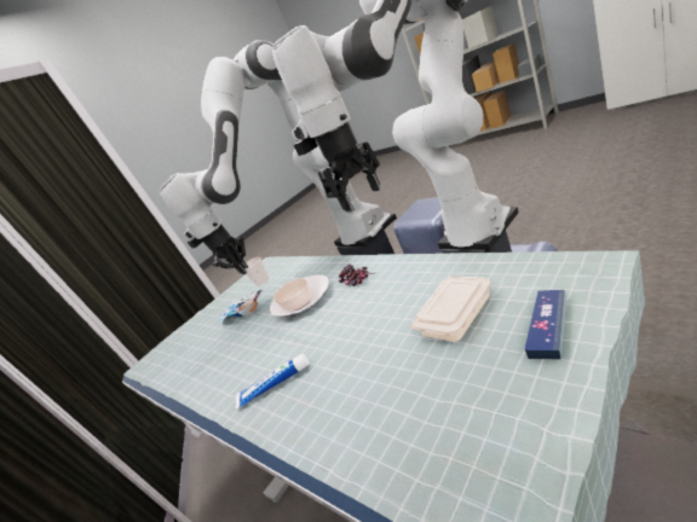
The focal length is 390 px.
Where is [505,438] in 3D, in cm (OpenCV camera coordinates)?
(24.3, 27.3, 58.2)

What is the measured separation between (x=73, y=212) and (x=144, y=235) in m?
0.303

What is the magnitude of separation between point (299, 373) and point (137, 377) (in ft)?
2.227

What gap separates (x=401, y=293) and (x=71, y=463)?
1.148 metres

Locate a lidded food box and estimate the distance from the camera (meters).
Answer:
(459,335), 0.793 meters

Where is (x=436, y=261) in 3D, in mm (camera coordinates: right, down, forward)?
(259, 2, 1113)

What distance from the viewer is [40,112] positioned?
175.6 centimetres

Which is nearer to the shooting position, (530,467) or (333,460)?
(530,467)

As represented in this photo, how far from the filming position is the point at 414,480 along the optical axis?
0.595m

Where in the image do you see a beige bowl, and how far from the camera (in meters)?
[291, 293], 1.284 meters

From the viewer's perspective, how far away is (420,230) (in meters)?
1.333

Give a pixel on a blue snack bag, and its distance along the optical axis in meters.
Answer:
(238, 312), 1.325 meters

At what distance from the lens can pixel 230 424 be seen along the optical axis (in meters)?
0.906

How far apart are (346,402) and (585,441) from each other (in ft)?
1.433

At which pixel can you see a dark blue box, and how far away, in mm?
[553,308], 722 mm

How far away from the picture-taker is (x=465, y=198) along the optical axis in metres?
1.028

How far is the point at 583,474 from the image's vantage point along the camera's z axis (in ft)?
1.609

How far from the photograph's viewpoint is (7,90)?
66.15 inches

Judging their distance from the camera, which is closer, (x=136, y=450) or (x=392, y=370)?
(x=392, y=370)

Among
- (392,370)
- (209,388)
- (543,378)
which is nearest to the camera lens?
(543,378)

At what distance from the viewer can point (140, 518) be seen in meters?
1.413
